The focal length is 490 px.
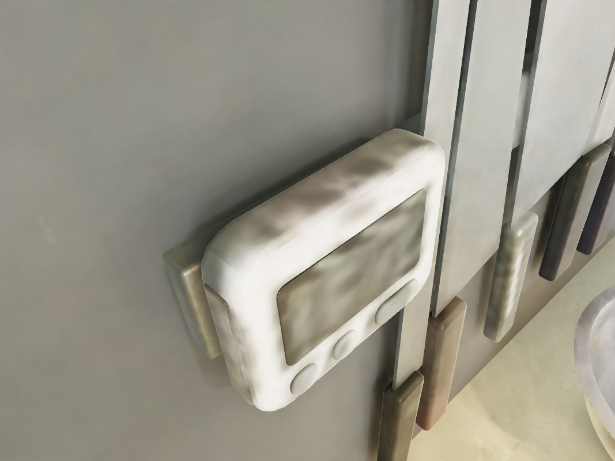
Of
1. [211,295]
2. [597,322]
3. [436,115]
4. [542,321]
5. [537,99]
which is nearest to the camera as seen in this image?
[211,295]

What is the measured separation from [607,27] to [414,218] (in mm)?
159

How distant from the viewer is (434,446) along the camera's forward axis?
0.365 meters

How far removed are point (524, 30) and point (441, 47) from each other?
0.050 meters

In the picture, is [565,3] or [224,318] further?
[565,3]

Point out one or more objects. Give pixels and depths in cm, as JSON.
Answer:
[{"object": "cleaver", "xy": [576, 81], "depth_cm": 23.3}, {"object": "kitchen timer", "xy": [308, 307], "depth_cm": 13.2}, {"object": "knife", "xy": [561, 237], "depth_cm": 33.0}]

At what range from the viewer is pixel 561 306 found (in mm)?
456

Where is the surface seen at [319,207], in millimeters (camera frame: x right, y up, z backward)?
(3, 6, -121)

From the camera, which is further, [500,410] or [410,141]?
[500,410]

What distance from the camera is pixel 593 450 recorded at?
356 mm

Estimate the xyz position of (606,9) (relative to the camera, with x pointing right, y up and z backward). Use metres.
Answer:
(0.131, 0.097, -0.219)

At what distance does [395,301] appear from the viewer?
167 mm

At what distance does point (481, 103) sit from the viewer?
182mm

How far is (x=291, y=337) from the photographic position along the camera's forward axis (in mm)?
133

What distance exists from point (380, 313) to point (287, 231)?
2.45 inches

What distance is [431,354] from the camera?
0.265 m

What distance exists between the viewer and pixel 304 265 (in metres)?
0.123
